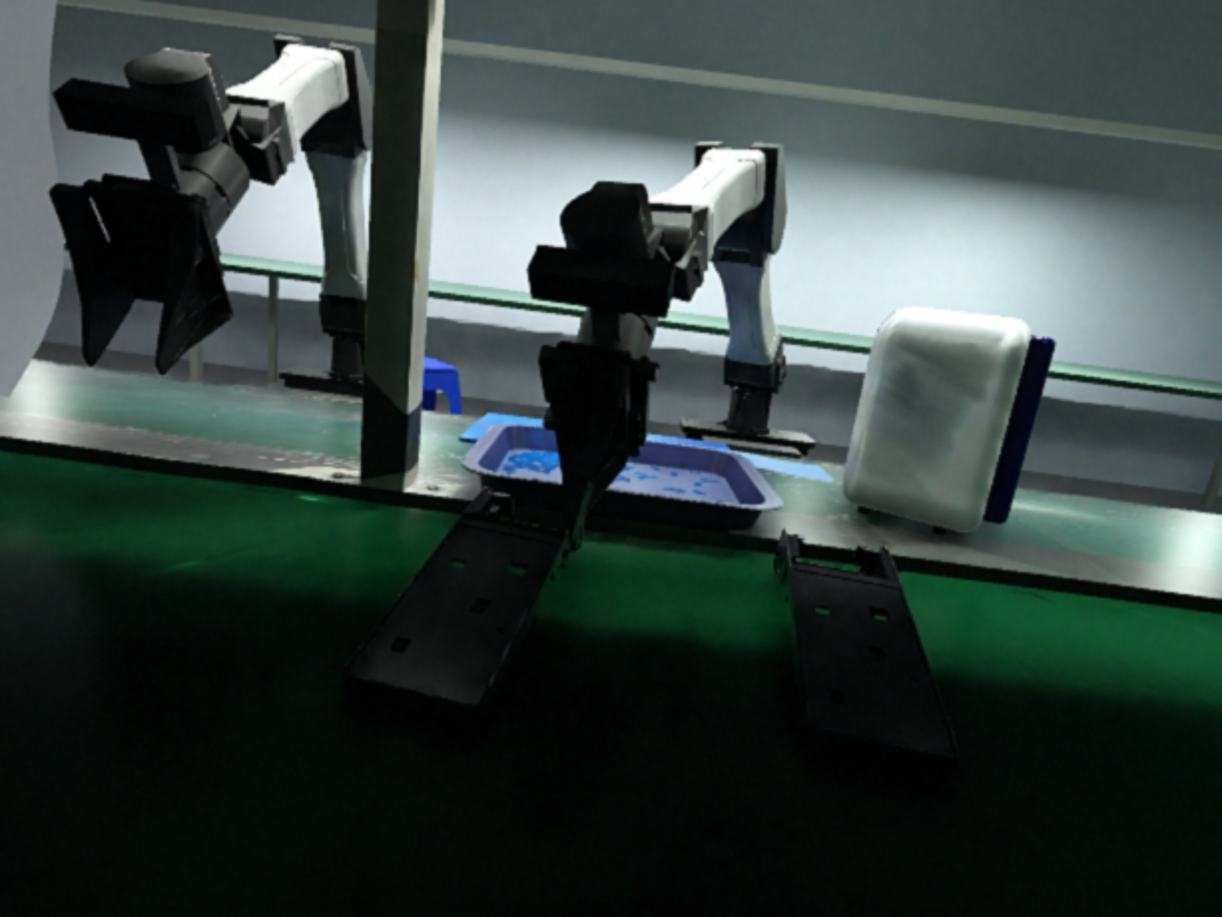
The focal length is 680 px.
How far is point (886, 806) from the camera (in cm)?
32.2
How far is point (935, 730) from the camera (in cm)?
35.8
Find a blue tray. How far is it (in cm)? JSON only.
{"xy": [730, 491], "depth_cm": 71.7}
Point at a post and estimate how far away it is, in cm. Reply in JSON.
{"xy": [391, 333], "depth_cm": 56.1}
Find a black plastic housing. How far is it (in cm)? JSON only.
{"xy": [447, 634], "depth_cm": 37.8}
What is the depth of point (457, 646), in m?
0.37
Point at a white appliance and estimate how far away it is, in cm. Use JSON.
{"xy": [937, 369], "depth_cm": 62.7}
